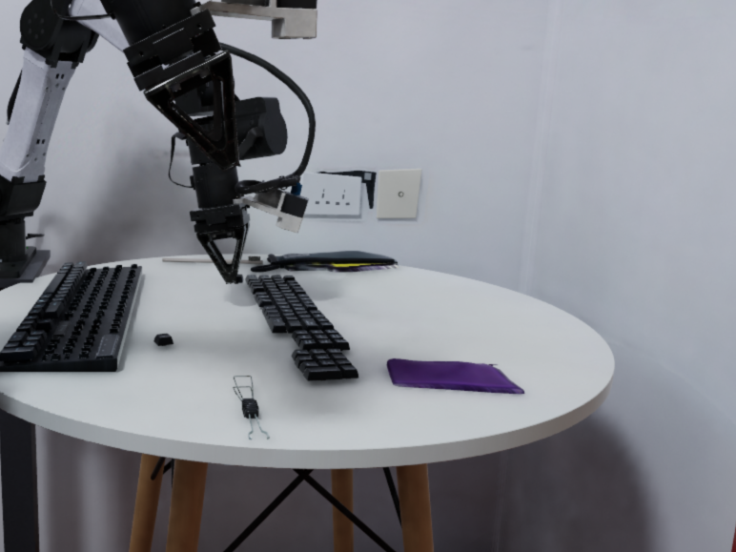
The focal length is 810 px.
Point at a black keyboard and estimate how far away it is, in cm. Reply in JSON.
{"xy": [92, 337], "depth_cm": 87.4}
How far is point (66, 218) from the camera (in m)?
1.43
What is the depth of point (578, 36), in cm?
133.8
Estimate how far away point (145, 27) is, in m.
0.56
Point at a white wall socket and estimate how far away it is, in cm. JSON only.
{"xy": [330, 188], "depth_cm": 144.3}
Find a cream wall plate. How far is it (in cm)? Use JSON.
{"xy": [398, 195], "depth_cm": 145.8}
